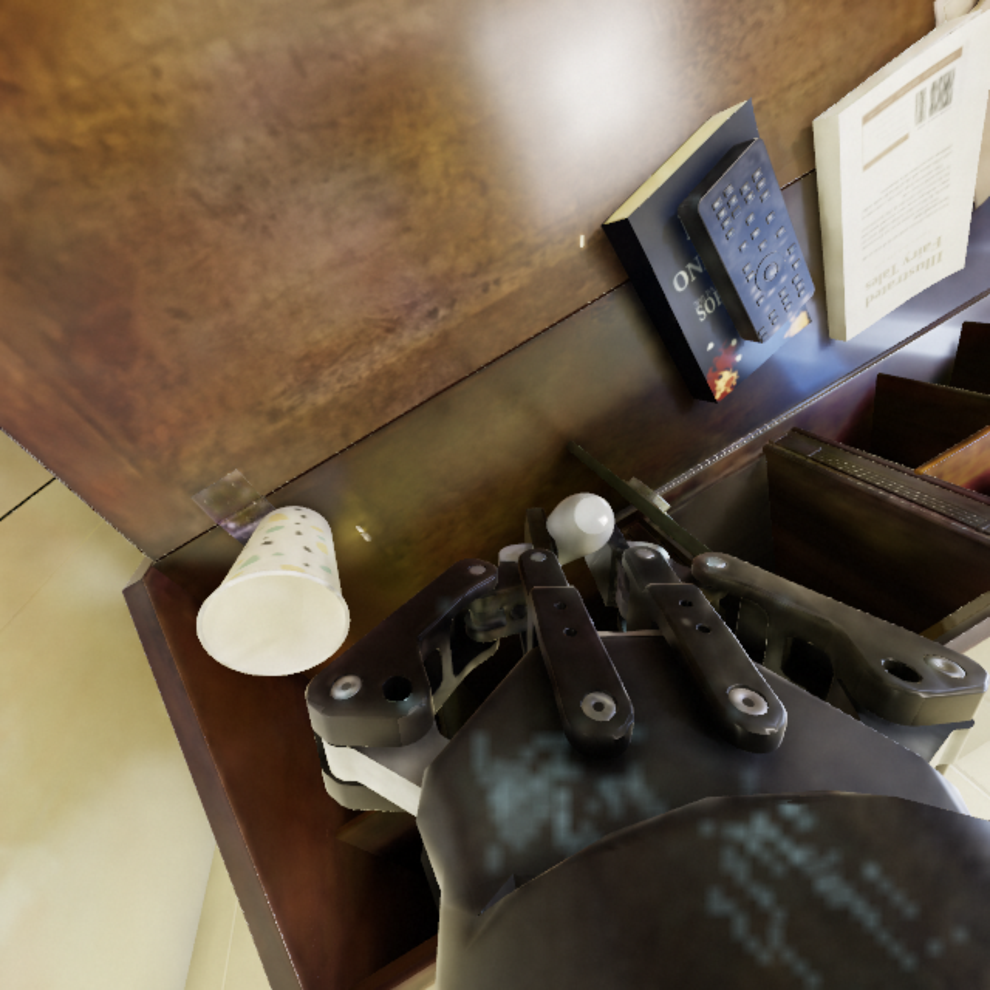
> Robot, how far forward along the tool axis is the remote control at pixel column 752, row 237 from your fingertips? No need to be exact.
19 cm
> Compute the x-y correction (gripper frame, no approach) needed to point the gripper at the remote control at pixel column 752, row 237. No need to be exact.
right: 16 cm, then up: 14 cm
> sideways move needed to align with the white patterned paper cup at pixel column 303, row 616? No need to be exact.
left: 18 cm
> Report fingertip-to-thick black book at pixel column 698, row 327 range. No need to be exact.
28 cm
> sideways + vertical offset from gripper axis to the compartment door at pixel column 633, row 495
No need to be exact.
right: 8 cm, then down: 4 cm
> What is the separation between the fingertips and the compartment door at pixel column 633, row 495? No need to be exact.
16 cm
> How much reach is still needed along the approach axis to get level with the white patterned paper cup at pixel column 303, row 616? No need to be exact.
13 cm
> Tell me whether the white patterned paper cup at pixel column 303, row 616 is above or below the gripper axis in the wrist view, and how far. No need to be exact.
down: 13 cm
